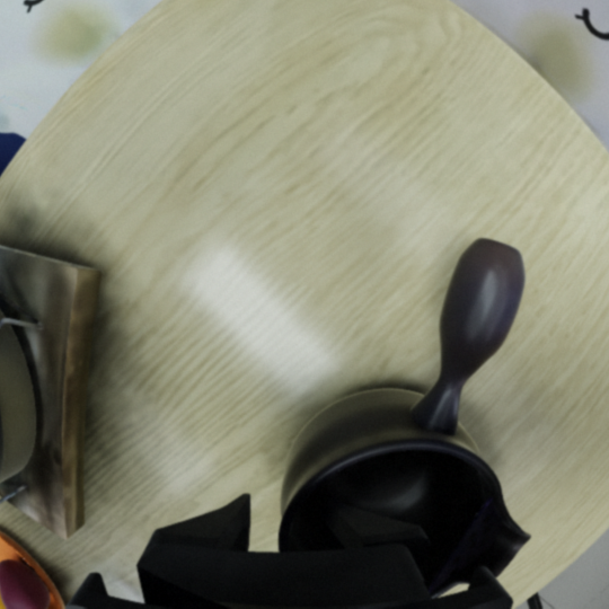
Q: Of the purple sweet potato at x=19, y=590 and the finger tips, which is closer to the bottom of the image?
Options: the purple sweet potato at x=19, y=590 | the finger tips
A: the purple sweet potato at x=19, y=590
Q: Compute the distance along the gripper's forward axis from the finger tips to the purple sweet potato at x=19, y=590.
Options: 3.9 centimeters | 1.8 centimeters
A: 3.9 centimeters
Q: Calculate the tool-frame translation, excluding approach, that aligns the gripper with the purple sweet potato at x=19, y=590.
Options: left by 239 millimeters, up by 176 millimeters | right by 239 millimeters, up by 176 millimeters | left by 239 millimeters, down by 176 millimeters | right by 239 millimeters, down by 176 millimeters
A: left by 239 millimeters, down by 176 millimeters
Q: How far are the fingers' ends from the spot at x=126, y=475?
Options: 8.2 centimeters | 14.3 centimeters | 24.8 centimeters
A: 14.3 centimeters
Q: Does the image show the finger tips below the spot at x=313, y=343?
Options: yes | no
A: yes
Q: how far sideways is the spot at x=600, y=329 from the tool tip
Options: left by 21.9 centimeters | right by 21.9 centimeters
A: right by 21.9 centimeters
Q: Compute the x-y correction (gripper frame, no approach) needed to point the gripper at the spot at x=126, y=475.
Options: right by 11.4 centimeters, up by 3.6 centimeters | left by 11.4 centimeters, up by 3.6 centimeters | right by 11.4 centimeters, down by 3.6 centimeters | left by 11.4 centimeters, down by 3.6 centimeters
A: left by 11.4 centimeters, down by 3.6 centimeters
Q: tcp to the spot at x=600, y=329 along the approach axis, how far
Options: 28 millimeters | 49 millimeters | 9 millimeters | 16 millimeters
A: 28 millimeters
